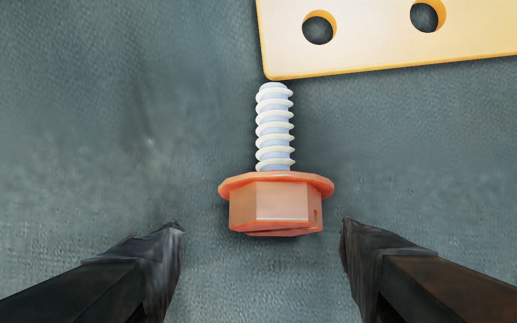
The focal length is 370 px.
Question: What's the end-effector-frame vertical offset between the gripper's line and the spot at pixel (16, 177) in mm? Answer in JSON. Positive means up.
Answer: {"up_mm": 5}

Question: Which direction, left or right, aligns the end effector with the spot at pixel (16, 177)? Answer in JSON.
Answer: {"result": "left"}

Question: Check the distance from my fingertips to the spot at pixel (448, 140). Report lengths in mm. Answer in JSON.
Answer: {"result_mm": 71}

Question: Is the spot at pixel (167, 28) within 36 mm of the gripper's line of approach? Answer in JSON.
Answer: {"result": false}

